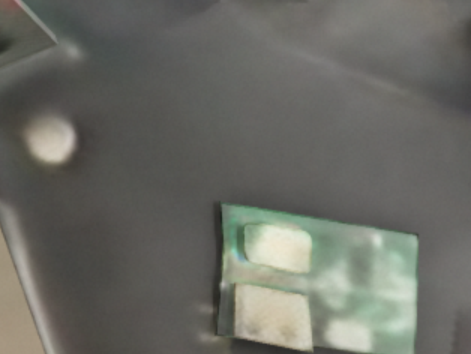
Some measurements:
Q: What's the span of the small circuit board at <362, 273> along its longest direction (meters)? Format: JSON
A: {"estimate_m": 0.037}
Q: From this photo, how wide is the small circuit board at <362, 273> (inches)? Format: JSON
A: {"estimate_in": 1.0}
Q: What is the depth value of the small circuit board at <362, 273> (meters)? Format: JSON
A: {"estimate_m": 0.185}
